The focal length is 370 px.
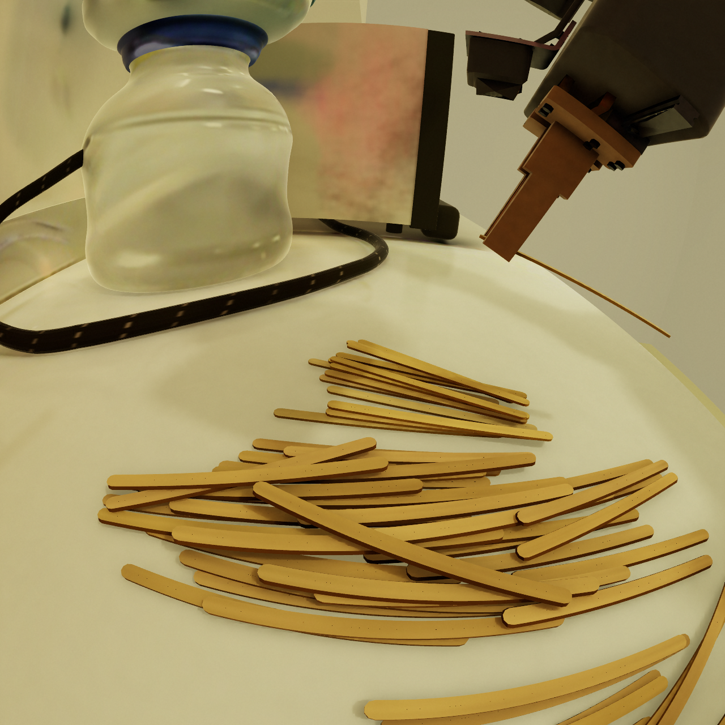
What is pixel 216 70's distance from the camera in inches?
9.63

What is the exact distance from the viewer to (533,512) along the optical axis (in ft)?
0.370

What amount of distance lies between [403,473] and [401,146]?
0.489 m

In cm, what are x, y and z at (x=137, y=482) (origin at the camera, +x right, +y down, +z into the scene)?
(-8.2, 4.3, 11.1)

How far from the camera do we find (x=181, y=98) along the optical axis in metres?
0.221

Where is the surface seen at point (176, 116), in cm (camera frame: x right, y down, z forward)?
(-14.9, -19.7, 22.2)

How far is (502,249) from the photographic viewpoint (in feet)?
0.446

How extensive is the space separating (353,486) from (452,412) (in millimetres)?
70

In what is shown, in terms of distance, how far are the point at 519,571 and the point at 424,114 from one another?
1.794ft

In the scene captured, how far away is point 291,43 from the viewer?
386 millimetres

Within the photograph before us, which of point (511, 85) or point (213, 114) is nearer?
point (511, 85)

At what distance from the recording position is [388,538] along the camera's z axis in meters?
0.101

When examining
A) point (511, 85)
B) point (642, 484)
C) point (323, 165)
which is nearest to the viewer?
point (511, 85)

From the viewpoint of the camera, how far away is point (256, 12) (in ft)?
0.733

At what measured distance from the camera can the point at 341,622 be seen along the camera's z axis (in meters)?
0.083

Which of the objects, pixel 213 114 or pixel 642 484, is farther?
pixel 213 114

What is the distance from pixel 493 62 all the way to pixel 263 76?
480 millimetres
